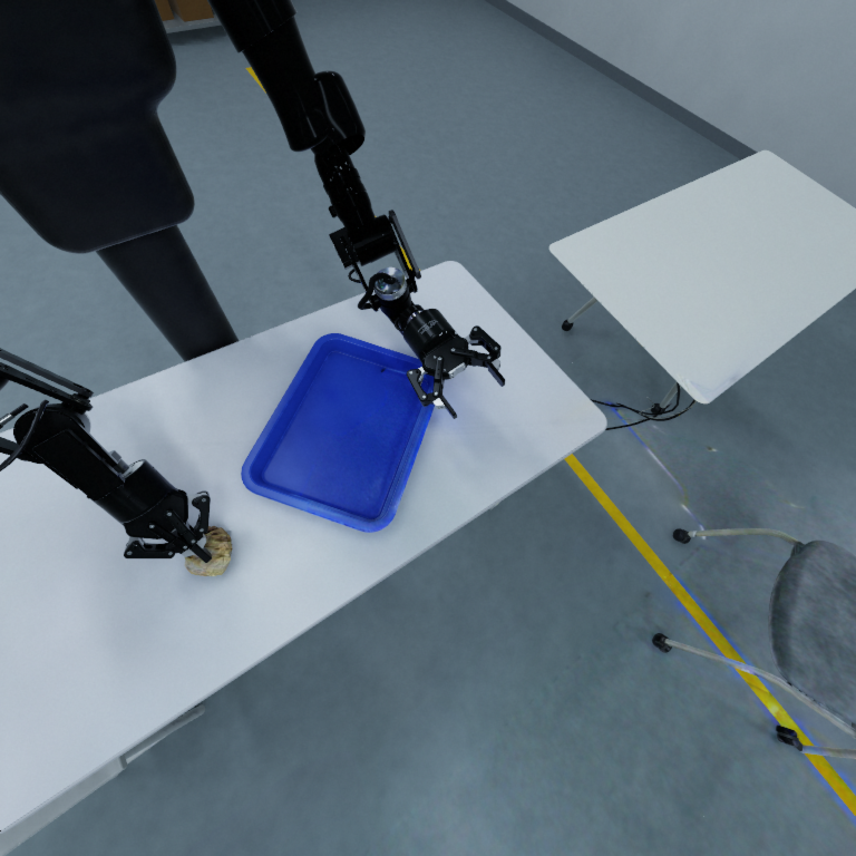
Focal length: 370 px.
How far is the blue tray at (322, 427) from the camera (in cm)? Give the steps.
Real size: about 29.1 cm
Edge pixels: (277, 405), (416, 455)
Size in the image = sqrt((416 - 277)^2 + (455 - 405)^2) = 148 px
Depth = focal length * real size / size in the image = 370 * 29.1 / 148 = 72.8 cm
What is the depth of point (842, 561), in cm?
110.7
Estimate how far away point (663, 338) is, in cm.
94.4
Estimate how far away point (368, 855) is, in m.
1.02
